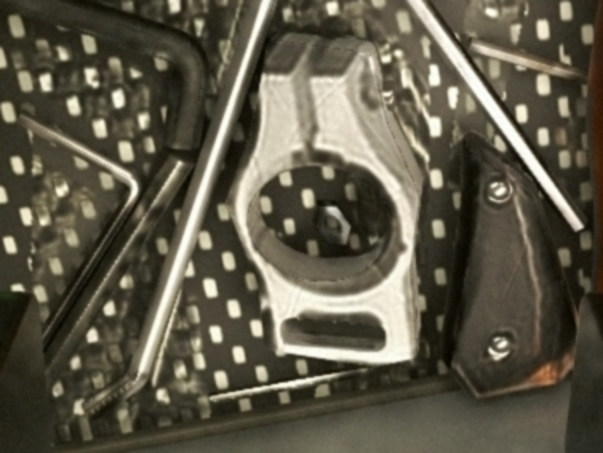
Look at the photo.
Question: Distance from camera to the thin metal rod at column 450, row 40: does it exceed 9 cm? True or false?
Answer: True.

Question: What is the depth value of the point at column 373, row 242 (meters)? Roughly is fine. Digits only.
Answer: 0.23

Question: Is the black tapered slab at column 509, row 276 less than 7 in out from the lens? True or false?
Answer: False.

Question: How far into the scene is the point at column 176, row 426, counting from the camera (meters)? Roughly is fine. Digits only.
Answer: 0.24

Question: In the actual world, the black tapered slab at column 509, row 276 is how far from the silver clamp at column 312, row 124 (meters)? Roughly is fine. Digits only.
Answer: 0.04

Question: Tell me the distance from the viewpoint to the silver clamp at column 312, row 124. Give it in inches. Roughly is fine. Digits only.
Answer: 8

